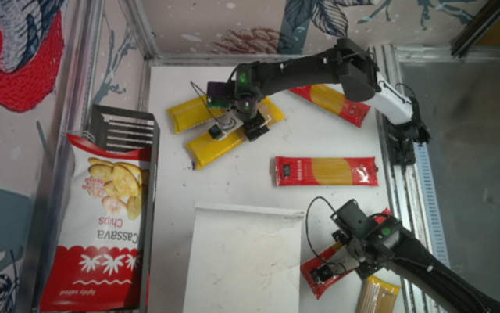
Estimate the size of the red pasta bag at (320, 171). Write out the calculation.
Physical size ≈ 29.9 cm
Edges: (275, 171), (377, 171)
Size in the image = 377 - 275 = 102 px
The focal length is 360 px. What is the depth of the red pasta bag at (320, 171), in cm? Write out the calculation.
Depth = focal length * physical size / size in the image = 360 * 29.9 / 102 = 105.5 cm
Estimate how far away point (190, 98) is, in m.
1.105
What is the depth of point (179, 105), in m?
1.070
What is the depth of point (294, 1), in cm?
98.2
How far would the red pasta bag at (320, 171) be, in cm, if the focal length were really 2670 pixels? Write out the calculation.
Depth = focal length * physical size / size in the image = 2670 * 29.9 / 102 = 782.7 cm
